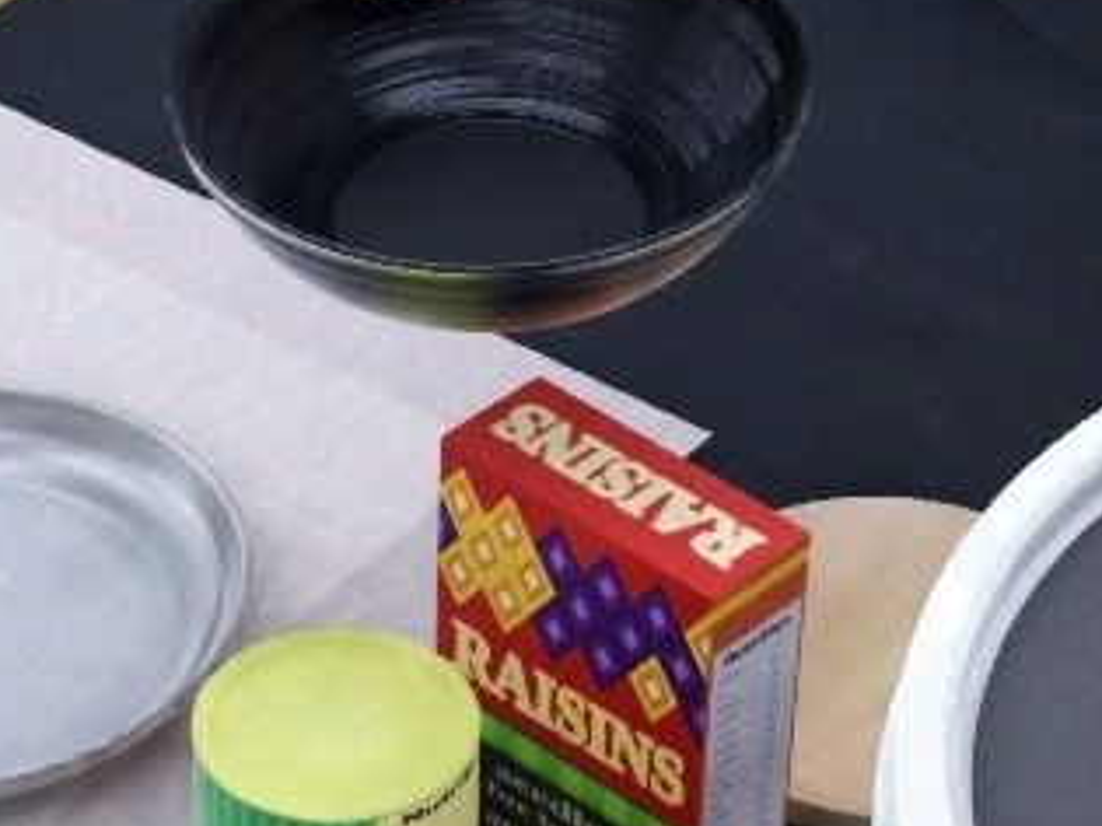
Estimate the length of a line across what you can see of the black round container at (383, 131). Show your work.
Real size ≈ 13.8 cm
Opposite edges: (168, 106), (807, 106)
Size in pixels = 807 - 168 = 639 px
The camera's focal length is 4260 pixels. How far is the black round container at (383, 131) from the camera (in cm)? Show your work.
Distance from the camera = focal length * real size / size in pixels = 4260 * 13.8 / 639 = 92.0 cm
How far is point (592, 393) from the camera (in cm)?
120.0
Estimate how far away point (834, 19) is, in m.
1.35
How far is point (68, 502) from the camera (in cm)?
116.6
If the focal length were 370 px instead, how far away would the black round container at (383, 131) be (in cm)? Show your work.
Distance from the camera = focal length * real size / size in pixels = 370 * 13.8 / 639 = 8.0 cm
